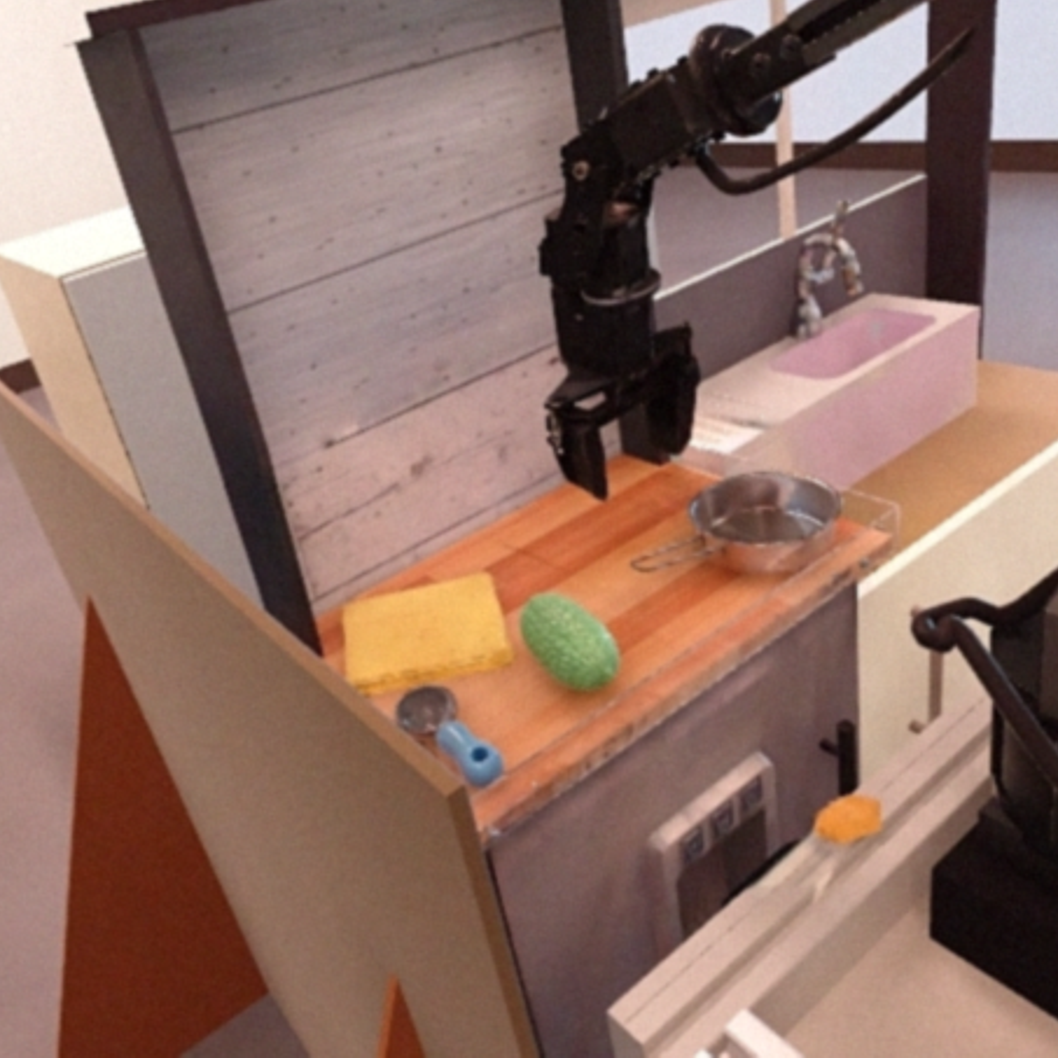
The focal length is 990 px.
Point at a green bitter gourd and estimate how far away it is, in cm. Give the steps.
Pixel: (564, 627)
Endpoints: (543, 667), (594, 616)
Size in pixels = sqrt((594 - 543)^2 + (667 - 616)^2) = 72 px
Physical size ≈ 4.2 cm
Depth = focal length * physical size / size in pixels = 990 * 4.2 / 72 = 57.8 cm
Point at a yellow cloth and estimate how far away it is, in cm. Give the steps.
Pixel: (433, 624)
Endpoints: (345, 652), (502, 617)
Size in pixels = sqrt((502 - 345)^2 + (652 - 617)^2) = 161 px
Physical size ≈ 10.5 cm
Depth = focal length * physical size / size in pixels = 990 * 10.5 / 161 = 64.6 cm
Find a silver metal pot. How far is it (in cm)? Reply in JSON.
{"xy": [750, 540], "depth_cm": 68.1}
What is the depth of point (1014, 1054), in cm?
40.4
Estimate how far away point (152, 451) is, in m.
1.18
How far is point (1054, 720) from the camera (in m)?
0.38
